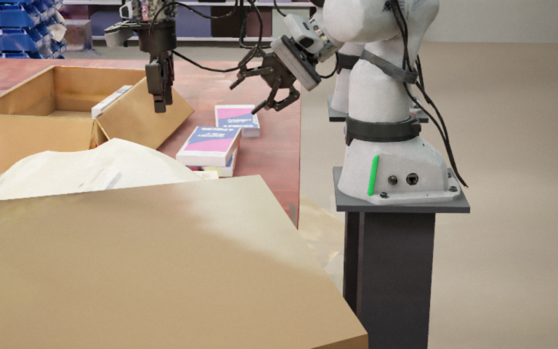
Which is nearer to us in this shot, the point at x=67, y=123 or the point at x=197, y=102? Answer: the point at x=67, y=123
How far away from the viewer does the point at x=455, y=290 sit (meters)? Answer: 3.63 meters
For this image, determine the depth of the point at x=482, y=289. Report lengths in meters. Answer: 3.65 meters
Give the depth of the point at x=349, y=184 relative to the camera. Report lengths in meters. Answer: 1.72 meters
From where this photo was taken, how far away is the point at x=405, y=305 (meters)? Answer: 1.78 meters
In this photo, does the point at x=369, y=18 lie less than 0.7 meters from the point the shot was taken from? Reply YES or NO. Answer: NO
